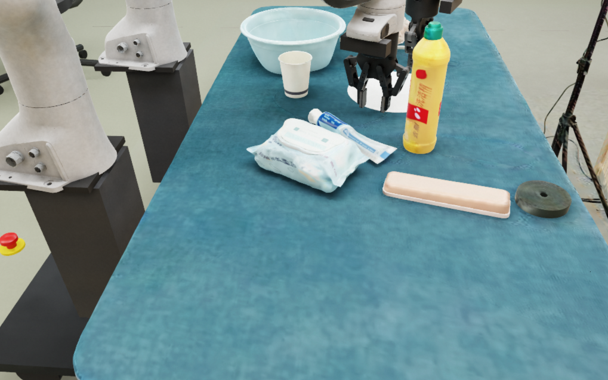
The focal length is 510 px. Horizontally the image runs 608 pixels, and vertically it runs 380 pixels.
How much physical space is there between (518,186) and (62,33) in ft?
2.485

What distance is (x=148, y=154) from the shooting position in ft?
4.741

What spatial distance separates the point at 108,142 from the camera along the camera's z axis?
3.068 feet

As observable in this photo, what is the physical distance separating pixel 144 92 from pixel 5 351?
2.527 ft

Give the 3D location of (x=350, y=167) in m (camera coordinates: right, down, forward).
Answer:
(0.079, -0.037, 0.861)

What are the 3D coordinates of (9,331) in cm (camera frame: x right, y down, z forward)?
(-80.3, 38.5, 138.6)

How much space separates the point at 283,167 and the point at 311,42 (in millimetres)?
415

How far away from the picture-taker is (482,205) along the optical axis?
79.6 centimetres

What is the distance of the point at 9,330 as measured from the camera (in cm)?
138.7

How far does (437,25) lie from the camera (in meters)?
0.820

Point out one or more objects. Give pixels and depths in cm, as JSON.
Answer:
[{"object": "dark round disc", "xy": [527, 198], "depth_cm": 81.0}, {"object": "blue basin", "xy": [315, 34], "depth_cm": 135.7}, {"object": "wet wipes pack", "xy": [318, 145], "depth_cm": 85.2}, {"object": "paper cup", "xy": [298, 80], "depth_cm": 110.9}, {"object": "yellow bottle", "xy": [425, 99], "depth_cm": 87.9}, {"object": "pink long case", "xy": [473, 199], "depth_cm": 79.9}]

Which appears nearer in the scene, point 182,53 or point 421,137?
point 421,137

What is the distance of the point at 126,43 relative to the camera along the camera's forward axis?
1260mm

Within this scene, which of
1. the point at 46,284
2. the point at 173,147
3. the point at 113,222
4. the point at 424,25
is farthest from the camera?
the point at 46,284

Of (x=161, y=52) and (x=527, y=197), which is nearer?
(x=527, y=197)

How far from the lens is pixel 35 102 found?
0.806 m

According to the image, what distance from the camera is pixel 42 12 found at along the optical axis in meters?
0.702

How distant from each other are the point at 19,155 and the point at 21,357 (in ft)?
2.359
